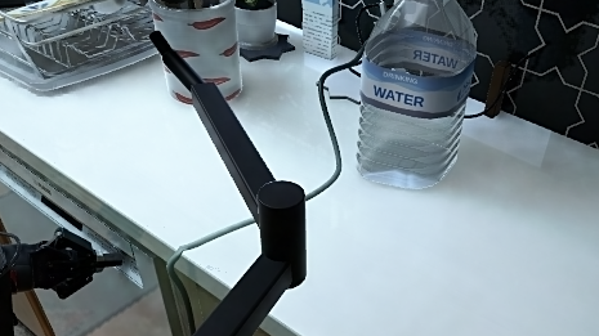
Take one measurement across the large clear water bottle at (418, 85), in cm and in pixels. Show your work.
Physical span ≈ 16.4 cm
Edges: (361, 76), (468, 94)
Span in pixels = √((468 − 361)² + (94 − 76)²) = 109 px
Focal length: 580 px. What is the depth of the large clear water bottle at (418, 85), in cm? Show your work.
Distance = focal length × physical span / span in pixels = 580 × 16.4 / 109 = 87.3 cm
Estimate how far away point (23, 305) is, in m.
1.598
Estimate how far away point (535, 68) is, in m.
1.027
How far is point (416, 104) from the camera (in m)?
0.801
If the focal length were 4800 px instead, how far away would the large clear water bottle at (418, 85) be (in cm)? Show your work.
Distance = focal length × physical span / span in pixels = 4800 × 16.4 / 109 = 722.2 cm
